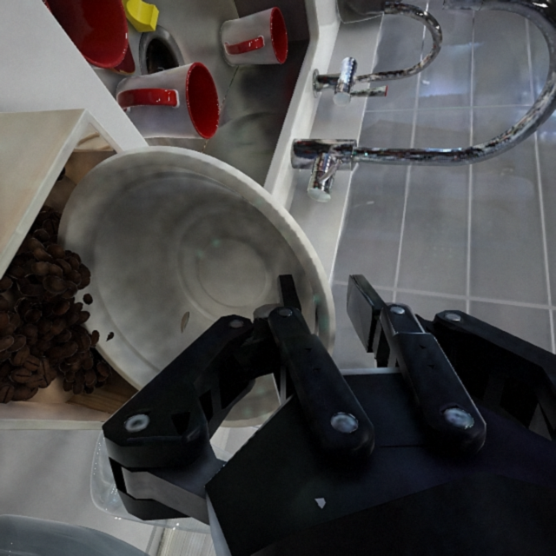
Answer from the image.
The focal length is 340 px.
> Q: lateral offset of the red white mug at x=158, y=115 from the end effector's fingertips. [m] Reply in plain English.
Something like 0.154 m left.
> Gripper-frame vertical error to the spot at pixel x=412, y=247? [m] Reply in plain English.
The TCP, moving up or down in the gripper's own frame to center on the spot at pixel x=412, y=247, needs to go 0.099 m down.
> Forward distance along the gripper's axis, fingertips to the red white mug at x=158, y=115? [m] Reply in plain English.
About 0.331 m along the axis.
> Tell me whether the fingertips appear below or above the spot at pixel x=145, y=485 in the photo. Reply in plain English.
In the photo, the fingertips are above the spot at pixel x=145, y=485.
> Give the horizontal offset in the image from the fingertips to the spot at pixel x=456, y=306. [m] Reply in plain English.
Roughly 0.261 m right.
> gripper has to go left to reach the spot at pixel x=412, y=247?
No.
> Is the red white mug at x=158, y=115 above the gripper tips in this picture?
Yes.
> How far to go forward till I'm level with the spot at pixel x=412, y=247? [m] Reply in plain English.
About 0.364 m, forward only.
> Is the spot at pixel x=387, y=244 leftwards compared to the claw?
No.
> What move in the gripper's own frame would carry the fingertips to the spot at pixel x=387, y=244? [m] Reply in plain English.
Move 0.189 m right, 0.099 m down and 0.380 m forward.
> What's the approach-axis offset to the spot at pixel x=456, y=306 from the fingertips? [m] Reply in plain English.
Around 0.271 m forward.
